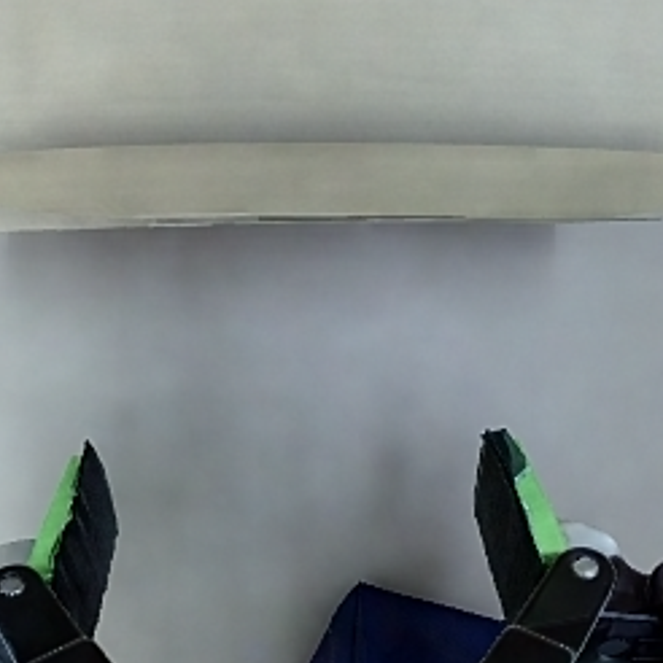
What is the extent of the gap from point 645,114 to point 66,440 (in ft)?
0.71

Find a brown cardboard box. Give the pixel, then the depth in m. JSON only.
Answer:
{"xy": [187, 9], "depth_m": 0.137}

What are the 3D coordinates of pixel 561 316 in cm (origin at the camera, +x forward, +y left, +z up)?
(24.1, -8.6, 0.5)

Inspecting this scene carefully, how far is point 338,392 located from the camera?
23.9cm

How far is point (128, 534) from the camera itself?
242 millimetres

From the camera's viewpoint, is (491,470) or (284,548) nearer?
(491,470)

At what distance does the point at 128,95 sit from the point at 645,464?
23.5 cm

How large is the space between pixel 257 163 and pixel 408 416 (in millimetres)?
135

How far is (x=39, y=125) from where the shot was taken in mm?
134

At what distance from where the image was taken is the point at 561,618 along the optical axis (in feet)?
0.32

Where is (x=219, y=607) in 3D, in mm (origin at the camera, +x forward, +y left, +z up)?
(249, 42, -109)

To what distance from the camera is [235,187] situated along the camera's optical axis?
13.6cm

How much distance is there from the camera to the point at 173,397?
235 mm

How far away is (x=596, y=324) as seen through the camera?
24.3 cm

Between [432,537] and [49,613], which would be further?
[432,537]

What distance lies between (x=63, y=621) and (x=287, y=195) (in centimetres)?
9.3

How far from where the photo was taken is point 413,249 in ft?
0.77
